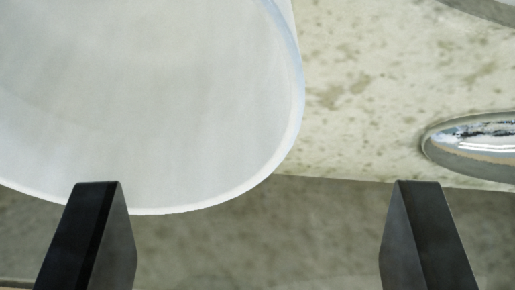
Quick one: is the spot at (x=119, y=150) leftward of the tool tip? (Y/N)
Y.
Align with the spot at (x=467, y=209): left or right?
Right.
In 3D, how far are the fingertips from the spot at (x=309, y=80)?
About 0.164 m.
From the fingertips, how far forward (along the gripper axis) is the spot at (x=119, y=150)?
About 0.049 m.
